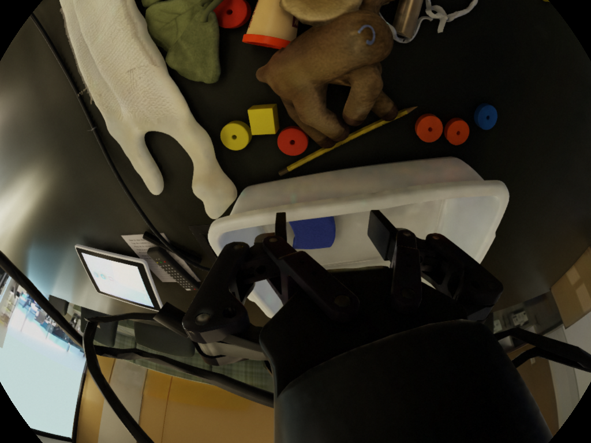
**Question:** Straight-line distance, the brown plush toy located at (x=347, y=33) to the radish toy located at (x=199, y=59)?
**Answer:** My estimate is 14.6cm.

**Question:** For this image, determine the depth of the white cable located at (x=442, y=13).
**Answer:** Depth: 12.7cm.

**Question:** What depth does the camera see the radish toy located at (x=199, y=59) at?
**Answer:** I'd say 17.9cm.

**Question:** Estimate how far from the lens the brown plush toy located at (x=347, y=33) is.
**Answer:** 12.9cm from the camera.

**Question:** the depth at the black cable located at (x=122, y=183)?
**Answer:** It's 29.1cm away.

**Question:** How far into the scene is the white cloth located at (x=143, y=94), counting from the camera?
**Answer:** Estimated at 19.5cm.

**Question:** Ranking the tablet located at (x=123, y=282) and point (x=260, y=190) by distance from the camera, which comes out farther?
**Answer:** The tablet located at (x=123, y=282) is the more distant one.

